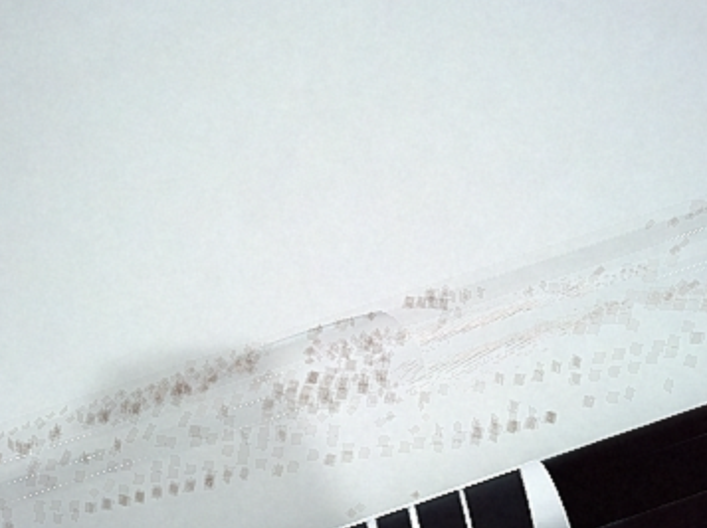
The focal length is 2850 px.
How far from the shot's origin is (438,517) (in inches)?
13.61

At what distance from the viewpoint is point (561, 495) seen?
0.35m

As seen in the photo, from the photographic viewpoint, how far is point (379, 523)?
1.139ft

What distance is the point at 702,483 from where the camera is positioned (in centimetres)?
34.8

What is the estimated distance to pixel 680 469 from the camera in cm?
34.7
